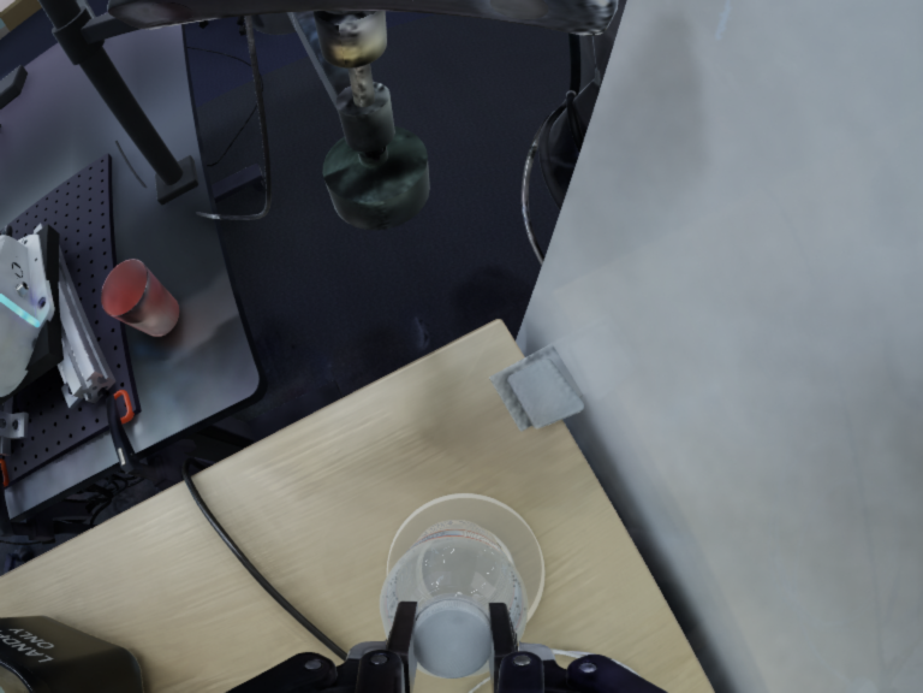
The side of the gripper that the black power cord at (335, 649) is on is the left.
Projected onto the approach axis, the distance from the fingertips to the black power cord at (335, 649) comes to 182 mm.
